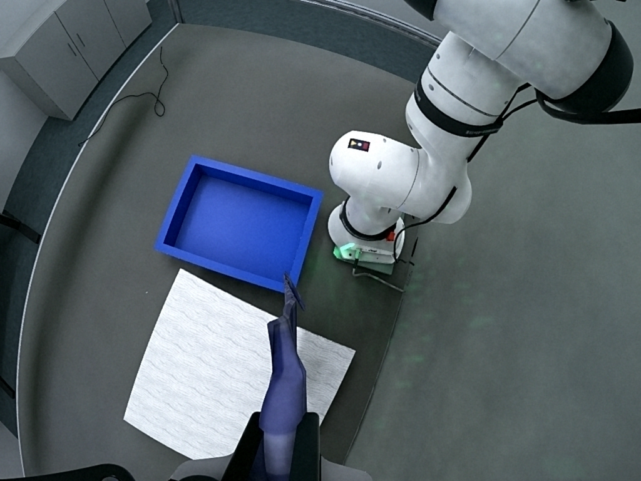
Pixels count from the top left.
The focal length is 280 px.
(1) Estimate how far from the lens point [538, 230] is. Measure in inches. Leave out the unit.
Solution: 13.2
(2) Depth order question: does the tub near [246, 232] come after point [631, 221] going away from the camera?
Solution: yes
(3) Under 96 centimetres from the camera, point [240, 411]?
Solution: yes
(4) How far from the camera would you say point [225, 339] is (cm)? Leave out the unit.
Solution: 59.2
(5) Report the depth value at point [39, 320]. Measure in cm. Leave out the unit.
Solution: 57.1
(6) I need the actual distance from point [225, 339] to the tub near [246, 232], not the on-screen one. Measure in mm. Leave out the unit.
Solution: 293
